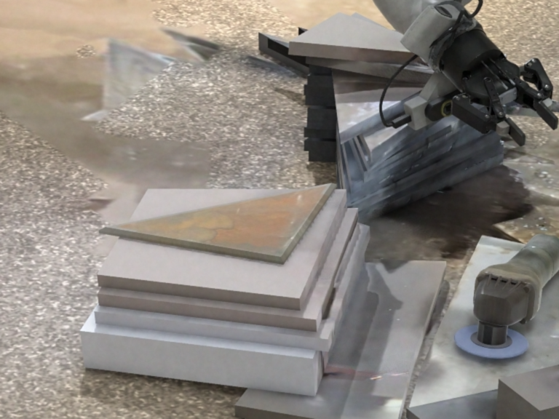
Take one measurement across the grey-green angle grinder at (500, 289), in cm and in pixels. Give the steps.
Actual span ~ 9.0 cm
Edge pixels: (475, 280), (539, 305)
Span in pixels = sqrt((539 - 475)**2 + (305 - 280)**2) = 69 px
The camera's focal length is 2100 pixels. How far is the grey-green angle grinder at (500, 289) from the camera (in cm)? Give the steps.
Distance from the camera = focal length * actual span / span in pixels = 2100 * 9.0 / 69 = 273.9 cm
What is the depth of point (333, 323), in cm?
259.7
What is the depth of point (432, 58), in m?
2.774
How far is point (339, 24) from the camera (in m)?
3.140
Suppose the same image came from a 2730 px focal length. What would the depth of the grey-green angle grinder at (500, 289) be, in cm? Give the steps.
Distance from the camera = focal length * actual span / span in pixels = 2730 * 9.0 / 69 = 356.1 cm
